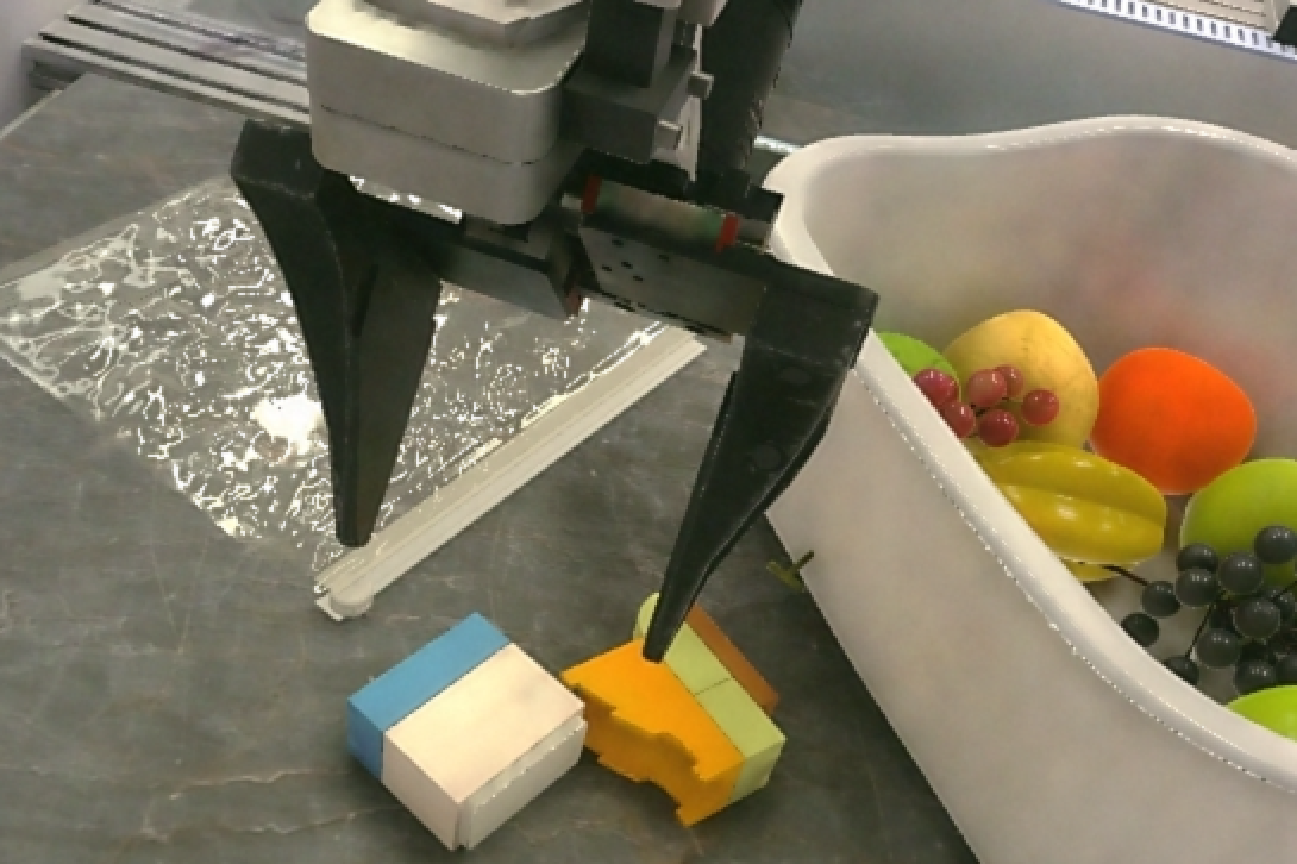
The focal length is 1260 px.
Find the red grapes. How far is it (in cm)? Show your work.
Pixel: (1045, 412)
Edge pixels: (984, 369), (987, 445)
Span in the image = sqrt((987 - 984)^2 + (445 - 369)^2) = 76 px
Actual span: about 3.2 cm
Distance from the camera = focal length * actual span / span in the image = 1260 * 3.2 / 76 = 53.1 cm
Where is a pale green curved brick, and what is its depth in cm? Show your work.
Pixel: (760, 755)
Edge pixels: (692, 628), (763, 785)
Span in the image = sqrt((763 - 692)^2 + (785 - 628)^2) = 172 px
Actual span: about 6.5 cm
Distance from the camera = focal length * actual span / span in the image = 1260 * 6.5 / 172 = 47.6 cm
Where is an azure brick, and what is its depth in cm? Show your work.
Pixel: (370, 722)
Edge pixels: (352, 751), (480, 616)
Span in the image = sqrt((480 - 352)^2 + (751 - 616)^2) = 186 px
Actual span: about 7.0 cm
Distance from the camera = focal length * actual span / span in the image = 1260 * 7.0 / 186 = 47.4 cm
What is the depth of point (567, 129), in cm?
19.9
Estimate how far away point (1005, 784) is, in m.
0.42
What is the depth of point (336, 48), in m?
0.19
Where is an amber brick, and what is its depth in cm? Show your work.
Pixel: (653, 720)
Edge pixels: (590, 662), (714, 811)
Span in the image = sqrt((714 - 590)^2 + (811 - 662)^2) = 194 px
Actual span: about 7.1 cm
Distance from the camera = focal length * actual span / span in the image = 1260 * 7.1 / 194 = 46.1 cm
